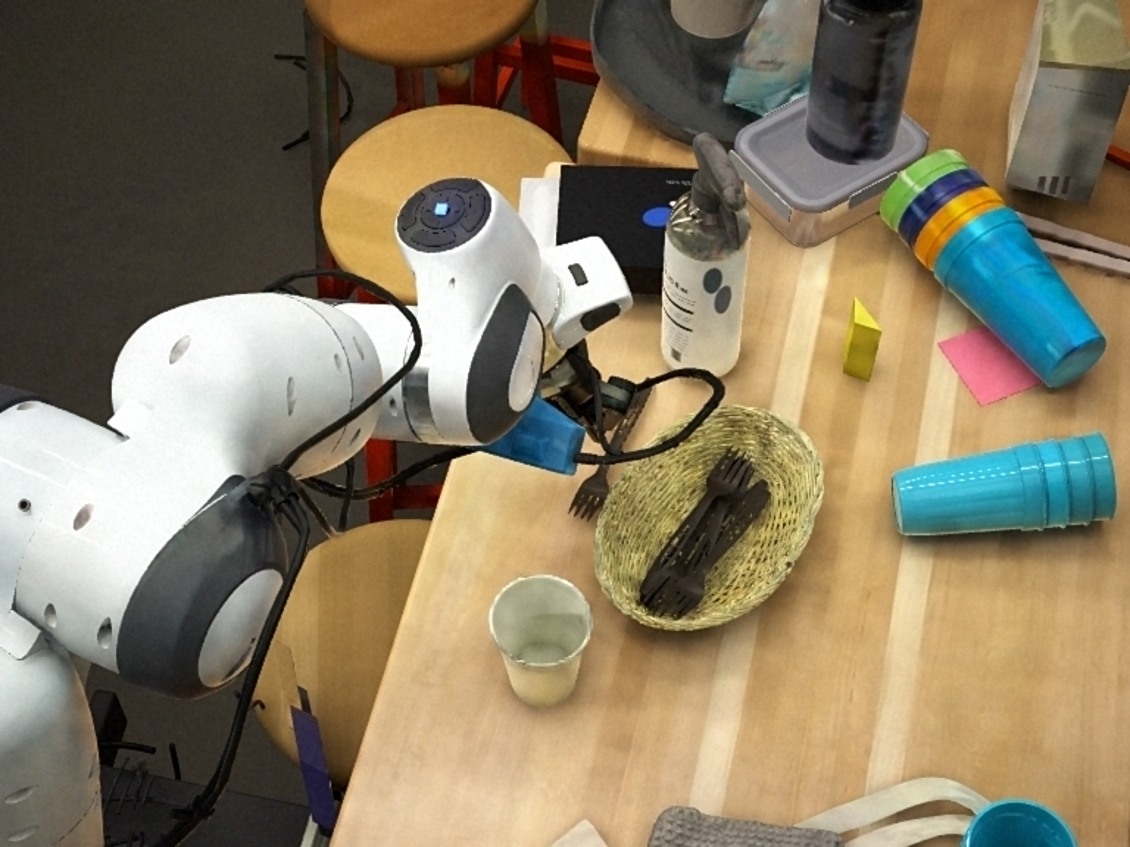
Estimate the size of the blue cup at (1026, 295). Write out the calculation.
Physical size ≈ 16.7 cm
Edges: (960, 229), (1094, 363)
Size in the image = √((1094 − 960)² + (363 − 229)²) = 190 px
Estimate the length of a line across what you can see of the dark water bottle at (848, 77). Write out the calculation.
Physical size ≈ 8.7 cm
Edges: (811, 72), (907, 85)
Size in the image = √((907 − 811)² + (85 − 72)²) = 97 px
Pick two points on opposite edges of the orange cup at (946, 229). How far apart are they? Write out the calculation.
Physical size ≈ 9.0 cm
Edges: (916, 256), (994, 189)
Size in the image = √((994 − 916)² + (256 − 189)²) = 103 px
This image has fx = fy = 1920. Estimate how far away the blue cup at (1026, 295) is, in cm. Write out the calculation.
Distance from the camera = focal length × physical size / size in the image = 1920 × 16.7 / 190 = 168.8 cm
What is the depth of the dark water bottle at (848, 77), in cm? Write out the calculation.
Distance from the camera = focal length × physical size / size in the image = 1920 × 8.7 / 97 = 172.2 cm
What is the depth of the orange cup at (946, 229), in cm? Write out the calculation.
Distance from the camera = focal length × physical size / size in the image = 1920 × 9.0 / 103 = 167.8 cm
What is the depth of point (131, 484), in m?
0.96
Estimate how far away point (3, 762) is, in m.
0.95
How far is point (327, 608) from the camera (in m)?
1.80
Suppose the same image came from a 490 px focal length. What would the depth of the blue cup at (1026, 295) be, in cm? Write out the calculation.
Distance from the camera = focal length × physical size / size in the image = 490 × 16.7 / 190 = 43.1 cm
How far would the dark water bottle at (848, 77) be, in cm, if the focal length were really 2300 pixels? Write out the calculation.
Distance from the camera = focal length × physical size / size in the image = 2300 × 8.7 / 97 = 206.3 cm
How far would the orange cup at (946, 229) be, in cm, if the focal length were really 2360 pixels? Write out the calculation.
Distance from the camera = focal length × physical size / size in the image = 2360 × 9.0 / 103 = 206.2 cm
